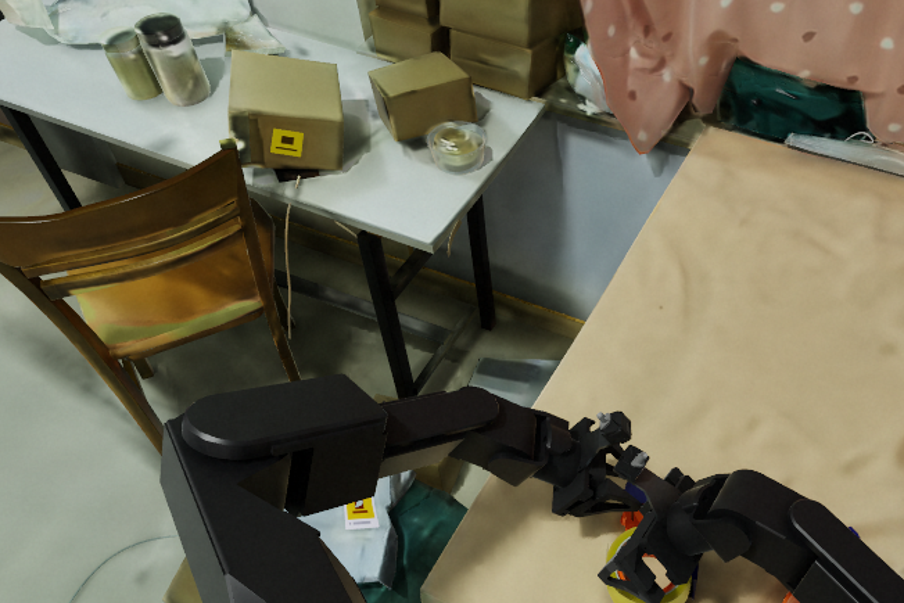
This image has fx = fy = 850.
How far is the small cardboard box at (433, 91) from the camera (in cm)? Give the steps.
Actual span ≈ 18.4 cm
Opposite edges: (377, 106), (472, 82)
Apparent span = √((472 − 377)² + (106 − 82)²) = 98 px
Depth = focal length × actual span ÷ apparent span = 850 × 18.4 ÷ 98 = 159.6 cm
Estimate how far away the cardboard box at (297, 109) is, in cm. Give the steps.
Actual span ≈ 18.7 cm
Opposite edges: (227, 108), (342, 111)
Apparent span = √((342 − 227)² + (111 − 108)²) = 115 px
Depth = focal length × actual span ÷ apparent span = 850 × 18.7 ÷ 115 = 138.2 cm
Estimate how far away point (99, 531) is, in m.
1.876
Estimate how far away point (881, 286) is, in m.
1.276
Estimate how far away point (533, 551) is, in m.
1.021
